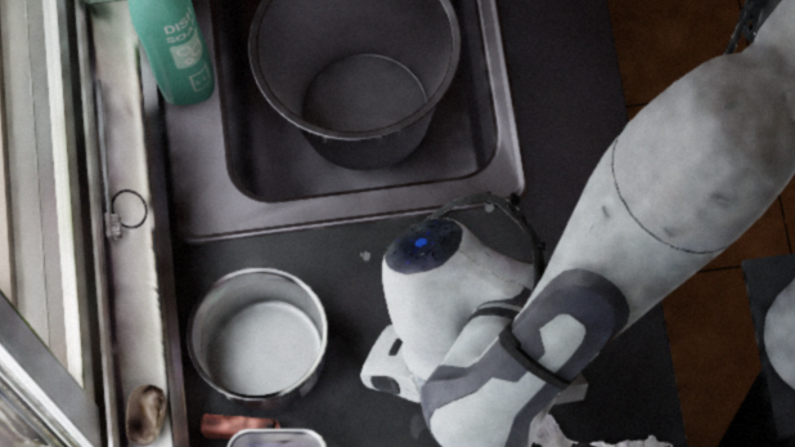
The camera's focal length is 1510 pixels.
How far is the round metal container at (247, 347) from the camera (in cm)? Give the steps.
Real size ≈ 14.6 cm
Edges: (257, 266), (257, 409)
Size in the image = 409 - 266 = 143 px
Distance from the camera = focal length · real size / size in the image = 1510 · 14.6 / 143 = 154.2 cm
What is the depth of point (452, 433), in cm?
120.2
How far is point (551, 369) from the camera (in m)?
1.118
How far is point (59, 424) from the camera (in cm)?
133.1
